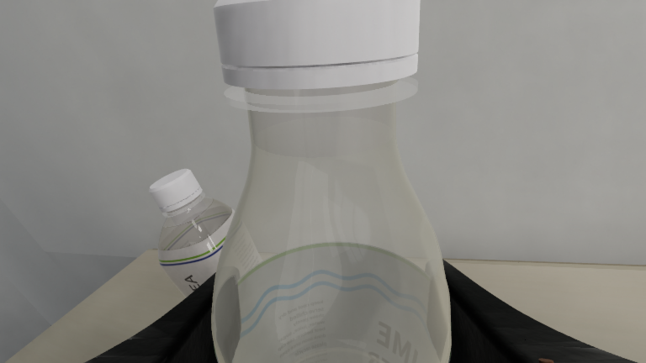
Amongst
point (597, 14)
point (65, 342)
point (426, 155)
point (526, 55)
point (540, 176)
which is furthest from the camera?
point (65, 342)

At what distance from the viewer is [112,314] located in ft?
1.863

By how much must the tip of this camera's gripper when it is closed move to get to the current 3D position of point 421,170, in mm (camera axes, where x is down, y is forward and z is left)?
(-49, 230, -97)

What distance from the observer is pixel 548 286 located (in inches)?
12.44

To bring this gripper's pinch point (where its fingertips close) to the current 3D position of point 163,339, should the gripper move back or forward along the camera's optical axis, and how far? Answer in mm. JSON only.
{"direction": "back", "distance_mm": 44}

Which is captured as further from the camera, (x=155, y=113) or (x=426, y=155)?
(x=155, y=113)

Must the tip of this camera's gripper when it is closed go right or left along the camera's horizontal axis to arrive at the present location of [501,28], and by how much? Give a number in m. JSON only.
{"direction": "right", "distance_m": 0.130}

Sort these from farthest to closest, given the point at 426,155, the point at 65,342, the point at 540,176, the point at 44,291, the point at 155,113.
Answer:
the point at 44,291 > the point at 65,342 > the point at 155,113 > the point at 426,155 > the point at 540,176

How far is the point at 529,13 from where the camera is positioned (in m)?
0.249

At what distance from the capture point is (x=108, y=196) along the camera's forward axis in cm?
72.8

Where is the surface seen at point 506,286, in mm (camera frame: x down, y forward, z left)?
(100, 333, -174)

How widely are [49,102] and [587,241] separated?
828 millimetres

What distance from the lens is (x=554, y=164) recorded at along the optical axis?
0.293 meters

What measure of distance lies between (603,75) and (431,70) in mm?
119

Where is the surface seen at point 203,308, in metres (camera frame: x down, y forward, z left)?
(0.034, 0.094, 0.032)

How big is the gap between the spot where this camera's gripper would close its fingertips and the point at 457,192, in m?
0.261

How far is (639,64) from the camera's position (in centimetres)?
23.6

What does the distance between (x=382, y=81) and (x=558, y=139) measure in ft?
0.934

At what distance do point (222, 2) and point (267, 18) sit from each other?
0.45 inches

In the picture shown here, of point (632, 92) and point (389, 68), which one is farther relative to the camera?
point (632, 92)

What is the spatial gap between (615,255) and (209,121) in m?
0.460

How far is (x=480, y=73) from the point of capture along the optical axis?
284mm

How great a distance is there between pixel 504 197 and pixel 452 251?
0.299 ft

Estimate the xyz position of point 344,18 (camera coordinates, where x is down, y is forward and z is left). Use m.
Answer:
(-0.025, 0.055, -0.003)

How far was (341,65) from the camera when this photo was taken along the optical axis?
5.8cm

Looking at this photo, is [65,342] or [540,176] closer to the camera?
[540,176]

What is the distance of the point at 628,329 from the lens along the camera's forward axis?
0.260 meters
